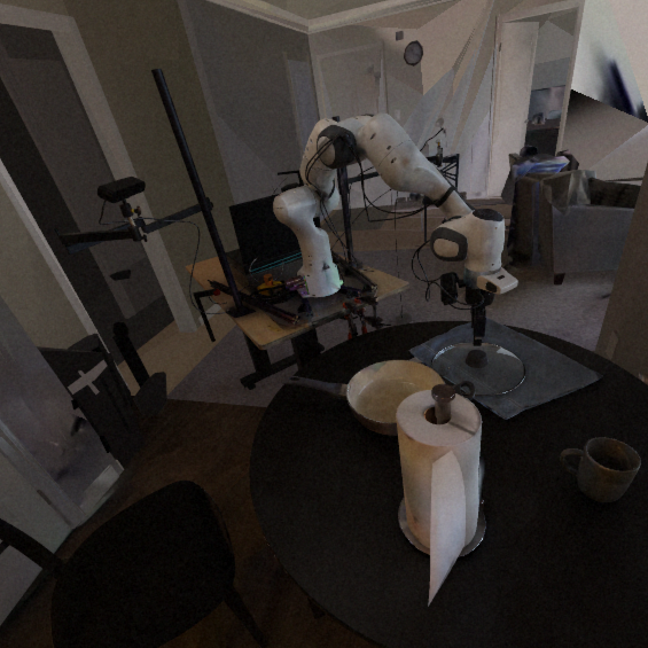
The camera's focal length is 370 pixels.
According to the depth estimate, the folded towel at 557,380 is 99 centimeters from the camera.
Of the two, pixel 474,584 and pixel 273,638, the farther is pixel 273,638.
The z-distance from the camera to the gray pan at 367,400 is 105 centimeters.
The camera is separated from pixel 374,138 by 96 centimeters.
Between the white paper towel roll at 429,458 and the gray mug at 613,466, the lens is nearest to the white paper towel roll.
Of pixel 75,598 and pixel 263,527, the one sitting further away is pixel 75,598.
